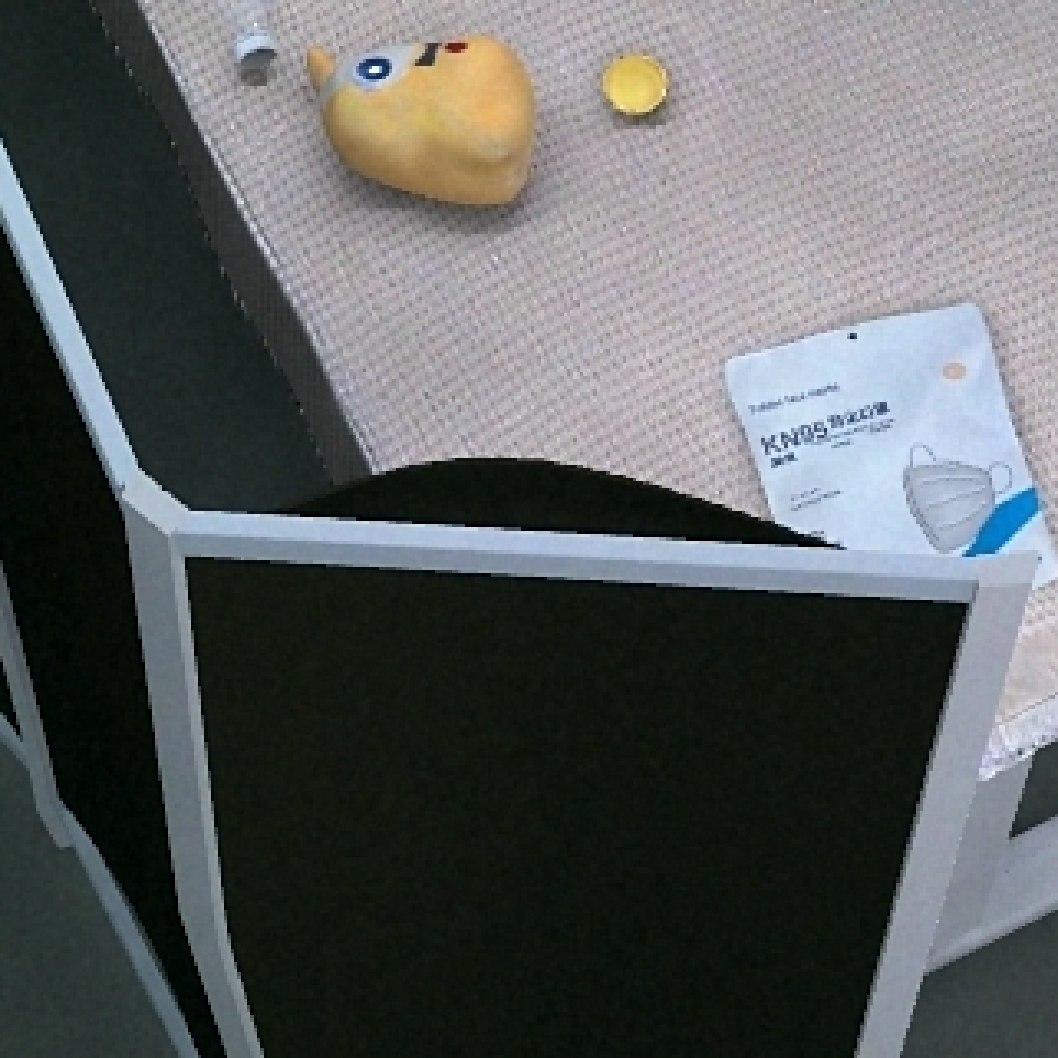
Tell me if the yellow plush toy is wider than 0.2m. Reply YES or NO. NO
Can you tell how far the yellow plush toy is from the camera? 3.73m
